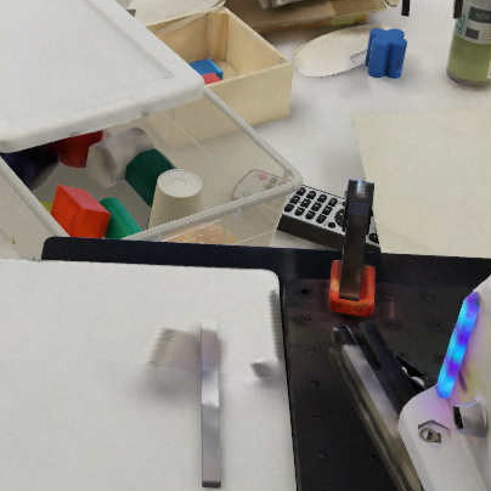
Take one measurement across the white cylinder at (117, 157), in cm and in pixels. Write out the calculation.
Actual size: about 6.4 cm
Opposite edges: (87, 171), (151, 143)
Size in the image = sqrt((151 - 87)^2 + (171 - 143)^2) = 70 px
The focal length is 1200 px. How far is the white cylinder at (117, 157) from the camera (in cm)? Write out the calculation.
Distance = focal length * actual size / size in the image = 1200 * 6.4 / 70 = 109.7 cm
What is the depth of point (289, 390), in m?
0.688
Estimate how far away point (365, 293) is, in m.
0.724
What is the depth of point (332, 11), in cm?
129.7
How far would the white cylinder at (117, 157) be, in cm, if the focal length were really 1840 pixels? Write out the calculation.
Distance = focal length * actual size / size in the image = 1840 * 6.4 / 70 = 168.2 cm
